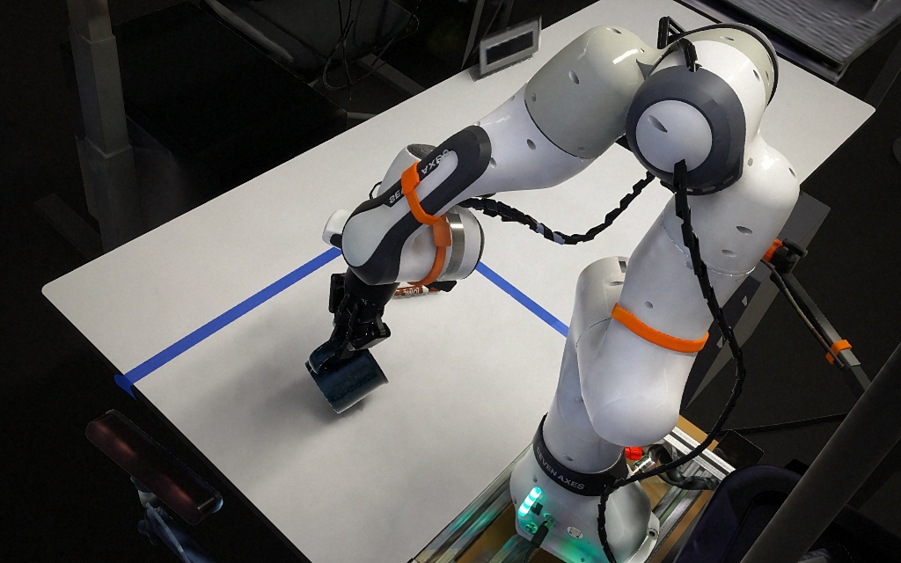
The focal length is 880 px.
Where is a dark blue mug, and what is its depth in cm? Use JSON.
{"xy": [361, 376], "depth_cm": 132.0}
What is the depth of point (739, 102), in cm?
76.3
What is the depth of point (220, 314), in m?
1.480
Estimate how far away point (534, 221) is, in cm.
100.7
